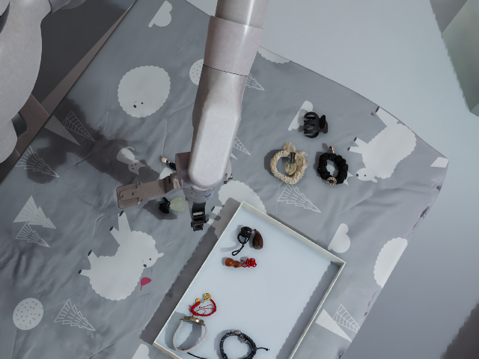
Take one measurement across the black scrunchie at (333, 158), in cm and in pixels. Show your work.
Physical size ≈ 7.1 cm
Opposite edges: (321, 155), (345, 179)
Apparent size = sqrt((345 - 321)^2 + (179 - 155)^2) = 34 px
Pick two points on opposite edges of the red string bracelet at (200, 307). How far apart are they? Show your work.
Physical size ≈ 4.9 cm
Opposite edges: (191, 313), (213, 301)
Apparent size = sqrt((213 - 191)^2 + (313 - 301)^2) = 25 px
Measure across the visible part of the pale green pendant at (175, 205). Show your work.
Physical size ≈ 5.1 cm
Opposite edges: (159, 205), (185, 205)
Apparent size = 185 - 159 = 26 px
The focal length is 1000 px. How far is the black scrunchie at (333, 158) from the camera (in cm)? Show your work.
Distance from the camera = focal length * physical size / apparent size = 1000 * 7.1 / 34 = 208.8 cm
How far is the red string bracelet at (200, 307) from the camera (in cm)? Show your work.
Distance from the camera = focal length * physical size / apparent size = 1000 * 4.9 / 25 = 196.0 cm
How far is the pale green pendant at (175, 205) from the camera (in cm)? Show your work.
Distance from the camera = focal length * physical size / apparent size = 1000 * 5.1 / 26 = 196.2 cm
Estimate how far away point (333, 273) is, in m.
2.00
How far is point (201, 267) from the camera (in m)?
1.94
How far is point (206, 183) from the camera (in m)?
1.64
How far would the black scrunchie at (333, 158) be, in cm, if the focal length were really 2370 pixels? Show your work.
Distance from the camera = focal length * physical size / apparent size = 2370 * 7.1 / 34 = 494.9 cm
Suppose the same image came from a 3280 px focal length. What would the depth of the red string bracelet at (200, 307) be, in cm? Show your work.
Distance from the camera = focal length * physical size / apparent size = 3280 * 4.9 / 25 = 642.9 cm
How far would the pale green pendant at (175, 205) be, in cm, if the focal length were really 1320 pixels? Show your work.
Distance from the camera = focal length * physical size / apparent size = 1320 * 5.1 / 26 = 258.9 cm
